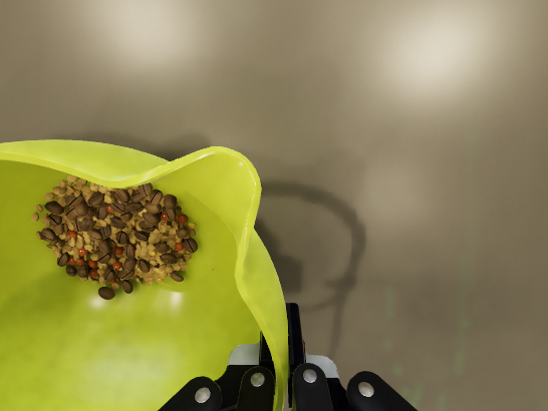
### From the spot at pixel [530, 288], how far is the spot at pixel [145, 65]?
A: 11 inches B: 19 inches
A: 11 inches

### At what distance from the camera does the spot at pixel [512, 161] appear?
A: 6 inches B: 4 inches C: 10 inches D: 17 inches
A: 6 inches

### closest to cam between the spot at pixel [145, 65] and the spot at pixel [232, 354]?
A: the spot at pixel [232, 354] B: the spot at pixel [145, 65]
A: the spot at pixel [232, 354]

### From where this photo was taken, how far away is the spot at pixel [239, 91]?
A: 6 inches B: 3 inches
A: 6 inches

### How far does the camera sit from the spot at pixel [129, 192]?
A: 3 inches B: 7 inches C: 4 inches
B: 7 inches

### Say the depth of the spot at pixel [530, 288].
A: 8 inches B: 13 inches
A: 8 inches

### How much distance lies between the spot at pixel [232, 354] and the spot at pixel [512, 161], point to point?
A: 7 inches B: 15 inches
A: 7 inches

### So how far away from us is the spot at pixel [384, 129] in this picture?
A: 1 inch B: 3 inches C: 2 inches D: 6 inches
D: 6 inches

